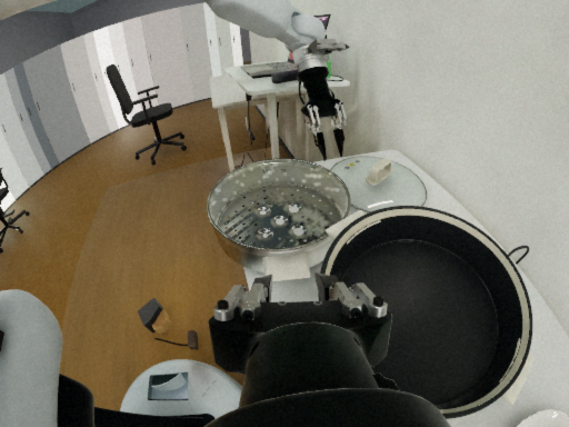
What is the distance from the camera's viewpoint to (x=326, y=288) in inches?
6.54

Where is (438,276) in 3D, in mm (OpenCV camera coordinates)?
(231, 94, 312)

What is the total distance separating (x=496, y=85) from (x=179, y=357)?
1.501 meters

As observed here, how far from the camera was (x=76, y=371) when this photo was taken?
2.615 ft

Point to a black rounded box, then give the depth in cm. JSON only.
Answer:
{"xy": [278, 77], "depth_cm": 72.2}

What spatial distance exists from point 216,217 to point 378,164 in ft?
1.398

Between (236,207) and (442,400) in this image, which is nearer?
(442,400)

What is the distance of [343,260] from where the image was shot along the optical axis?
0.326 metres

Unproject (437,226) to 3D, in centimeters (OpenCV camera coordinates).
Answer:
(24.6, 2.1, 34.4)

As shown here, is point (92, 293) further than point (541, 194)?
Yes

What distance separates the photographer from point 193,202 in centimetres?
181.3

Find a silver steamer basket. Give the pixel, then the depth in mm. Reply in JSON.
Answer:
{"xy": [251, 181], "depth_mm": 628}

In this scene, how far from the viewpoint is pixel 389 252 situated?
0.355 metres

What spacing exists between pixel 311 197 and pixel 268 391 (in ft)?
1.865

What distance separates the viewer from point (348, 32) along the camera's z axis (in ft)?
2.732

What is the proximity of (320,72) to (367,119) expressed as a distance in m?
0.555

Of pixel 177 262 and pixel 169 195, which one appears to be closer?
pixel 177 262

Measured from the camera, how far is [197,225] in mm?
1627

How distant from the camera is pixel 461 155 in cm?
53.1
